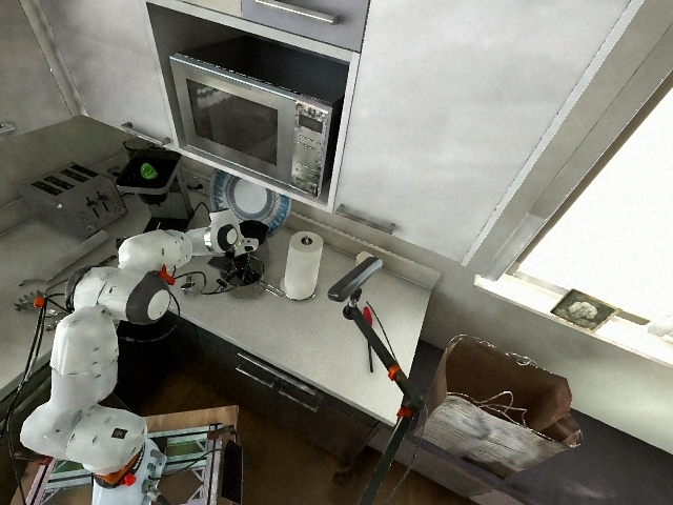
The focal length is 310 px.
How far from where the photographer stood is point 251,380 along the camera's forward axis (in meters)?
1.397

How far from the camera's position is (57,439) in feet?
2.137

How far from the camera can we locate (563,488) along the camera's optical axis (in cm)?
134.3

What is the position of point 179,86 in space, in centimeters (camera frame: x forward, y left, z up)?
(87.6, 44.7, 47.1)

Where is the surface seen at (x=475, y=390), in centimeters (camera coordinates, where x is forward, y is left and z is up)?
(138.9, -62.8, -62.3)

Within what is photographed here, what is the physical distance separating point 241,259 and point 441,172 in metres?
0.781

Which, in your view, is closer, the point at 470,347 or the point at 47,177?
the point at 470,347

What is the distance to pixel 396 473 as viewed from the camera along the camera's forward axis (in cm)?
169.3

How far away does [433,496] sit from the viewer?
1649mm

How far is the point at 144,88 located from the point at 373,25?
728mm

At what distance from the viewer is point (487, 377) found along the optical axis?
1274 millimetres

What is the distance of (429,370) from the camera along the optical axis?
1632mm

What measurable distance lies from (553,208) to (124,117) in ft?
4.808

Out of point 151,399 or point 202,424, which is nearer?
point 202,424

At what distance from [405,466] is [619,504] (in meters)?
0.932

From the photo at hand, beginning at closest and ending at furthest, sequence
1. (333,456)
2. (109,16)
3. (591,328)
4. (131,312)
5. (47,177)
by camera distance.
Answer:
(131,312)
(109,16)
(591,328)
(47,177)
(333,456)

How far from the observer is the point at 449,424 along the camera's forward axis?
1.179 meters
